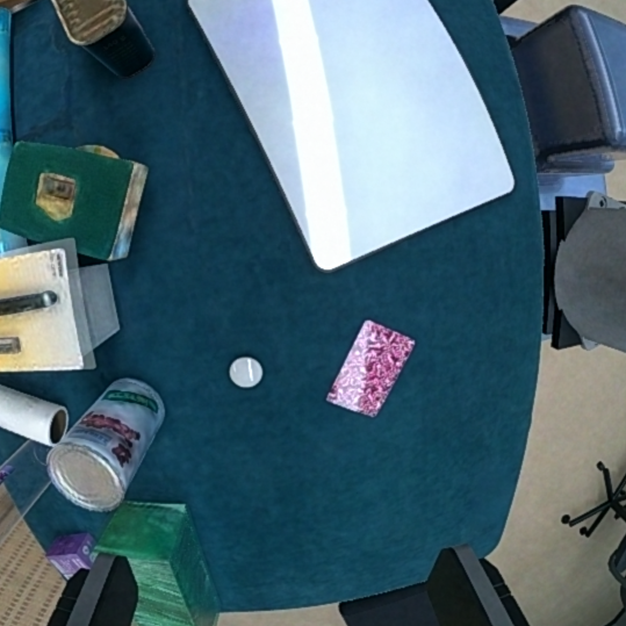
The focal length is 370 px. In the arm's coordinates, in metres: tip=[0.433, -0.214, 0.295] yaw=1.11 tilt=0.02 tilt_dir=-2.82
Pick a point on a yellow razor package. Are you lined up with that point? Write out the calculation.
Yellow razor package: pixel (42, 308)
Spot straight below the gripper: (274, 327)
Offset right in the picture ≈ -0.177 m
Offset up in the picture ≈ 0.034 m
Picture right, in the arm's axes = (cos(yaw), sin(yaw)) = (cos(1.11), sin(1.11)) = (0.445, 0.896)
Picture up, in the arm's axes = (-sin(yaw), cos(yaw)) = (-0.896, 0.445)
Move = offset right · picture right + offset up · picture up = -0.177 · (0.445, 0.896) + 0.034 · (-0.896, 0.445) = (-0.109, -0.143) m
New position = tip + move = (0.433, -0.214) + (-0.109, -0.143) = (0.324, -0.357) m
Length of the move = √((-0.109)² + (-0.143)²) = 0.180 m
Lined up (within 0.02 m)? 0.180 ≥ 0.02, so no
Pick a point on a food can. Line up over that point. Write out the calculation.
Food can: pixel (99, 453)
Spot straight below the gripper: (274, 327)
Offset right in the picture ≈ -0.123 m
Offset up in the picture ≈ -0.061 m
Picture right, in the arm's axes = (cos(yaw), sin(yaw)) = (cos(1.11), sin(1.11)) = (0.445, 0.896)
Picture up, in the arm's axes = (-sin(yaw), cos(yaw)) = (-0.896, 0.445)
Move = offset right · picture right + offset up · picture up = -0.123 · (0.445, 0.896) + (-0.061) · (-0.896, 0.445) = (0.000, -0.137) m
New position = tip + move = (0.433, -0.214) + (0.000, -0.137) = (0.433, -0.351) m
Length of the move = √(0.000² + (-0.137)²) = 0.137 m
Already lined up (within 0.02 m)? 0.137 ≥ 0.02, so no
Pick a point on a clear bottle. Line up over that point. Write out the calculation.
Clear bottle: pixel (30, 479)
Spot straight below the gripper: (274, 327)
Offset right in the picture ≈ -0.254 m
Offset up in the picture ≈ -0.154 m
Picture right, in the arm's axes = (cos(yaw), sin(yaw)) = (cos(1.11), sin(1.11)) = (0.445, 0.896)
Picture up, in the arm's axes = (-sin(yaw), cos(yaw)) = (-0.896, 0.445)
Move = offset right · picture right + offset up · picture up = -0.254 · (0.445, 0.896) + (-0.154) · (-0.896, 0.445) = (0.025, -0.296) m
New position = tip + move = (0.433, -0.214) + (0.025, -0.296) = (0.458, -0.510) m
Length of the move = √(0.025² + (-0.296)²) = 0.297 m
Already lined up (within 0.02 m)? 0.297 ≥ 0.02, so no
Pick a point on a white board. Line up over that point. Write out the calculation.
White board: pixel (344, 37)
Spot straight below the gripper: (274, 327)
Offset right in the picture ≈ 0.062 m
Offset up in the picture ≈ 0.270 m
Picture right, in the arm's axes = (cos(yaw), sin(yaw)) = (cos(1.11), sin(1.11)) = (0.445, 0.896)
Picture up, in the arm's axes = (-sin(yaw), cos(yaw)) = (-0.896, 0.445)
Move = offset right · picture right + offset up · picture up = 0.062 · (0.445, 0.896) + 0.270 · (-0.896, 0.445) = (-0.214, 0.176) m
New position = tip + move = (0.433, -0.214) + (-0.214, 0.176) = (0.219, -0.038) m
Length of the move = √((-0.214)² + 0.176²) = 0.277 m
Already lined up (within 0.02 m)? 0.277 ≥ 0.02, so no
